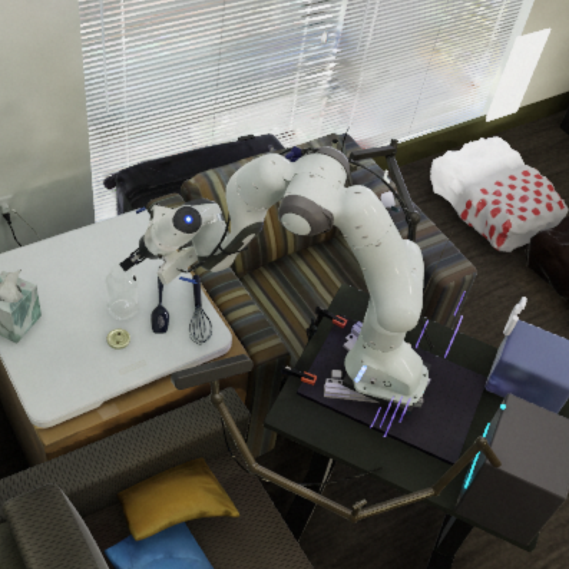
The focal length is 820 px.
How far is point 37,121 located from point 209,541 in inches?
56.96

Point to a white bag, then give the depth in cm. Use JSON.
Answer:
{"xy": [516, 207], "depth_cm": 360.3}

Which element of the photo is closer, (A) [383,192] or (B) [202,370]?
(B) [202,370]

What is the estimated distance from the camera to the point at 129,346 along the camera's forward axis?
7.455 ft

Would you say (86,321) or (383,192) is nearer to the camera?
(86,321)

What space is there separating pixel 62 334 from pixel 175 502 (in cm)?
57.4

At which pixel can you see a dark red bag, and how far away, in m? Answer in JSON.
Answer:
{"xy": [562, 264], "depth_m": 3.434}

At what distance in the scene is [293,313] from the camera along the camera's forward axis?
107.38 inches

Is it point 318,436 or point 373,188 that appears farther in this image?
point 373,188

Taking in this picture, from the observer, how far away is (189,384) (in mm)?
1690

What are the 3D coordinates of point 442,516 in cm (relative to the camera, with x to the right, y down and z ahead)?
(53.9, 79.5, 279.6)

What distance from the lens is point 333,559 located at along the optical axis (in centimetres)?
264.9

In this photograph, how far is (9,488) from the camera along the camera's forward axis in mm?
2012

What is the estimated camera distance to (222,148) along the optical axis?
10.480 ft

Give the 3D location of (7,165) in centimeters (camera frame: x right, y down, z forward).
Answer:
(-92.4, -39.8, 271.9)

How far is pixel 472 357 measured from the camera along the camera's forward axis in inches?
91.22

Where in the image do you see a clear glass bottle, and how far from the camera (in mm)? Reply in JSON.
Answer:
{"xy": [118, 297], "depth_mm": 2242}

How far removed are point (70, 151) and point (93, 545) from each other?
1439mm

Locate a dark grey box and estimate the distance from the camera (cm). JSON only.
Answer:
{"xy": [532, 457], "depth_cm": 182.8}

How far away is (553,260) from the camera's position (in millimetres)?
3452

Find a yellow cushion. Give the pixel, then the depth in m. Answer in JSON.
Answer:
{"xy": [195, 489], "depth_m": 2.118}

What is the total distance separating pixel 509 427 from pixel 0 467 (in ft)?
5.629
